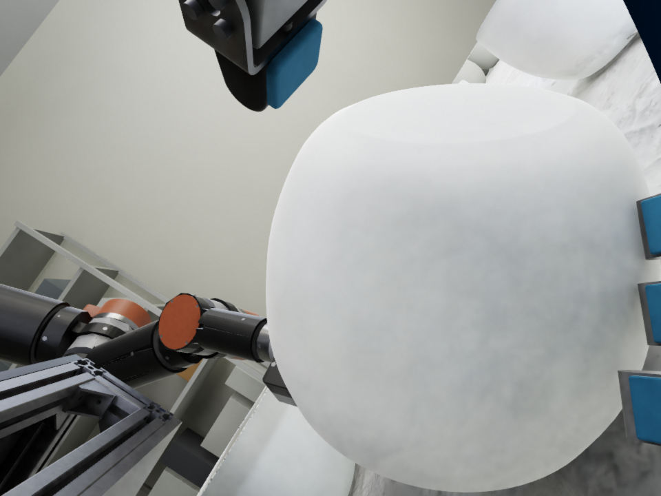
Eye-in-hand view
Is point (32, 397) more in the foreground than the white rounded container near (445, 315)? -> no
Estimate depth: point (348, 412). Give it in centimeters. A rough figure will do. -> 20 cm
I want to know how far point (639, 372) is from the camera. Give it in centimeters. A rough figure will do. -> 16 cm
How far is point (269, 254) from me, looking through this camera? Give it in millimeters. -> 236 mm
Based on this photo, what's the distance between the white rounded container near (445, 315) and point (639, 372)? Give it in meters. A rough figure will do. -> 0.07 m
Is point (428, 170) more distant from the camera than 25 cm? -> no
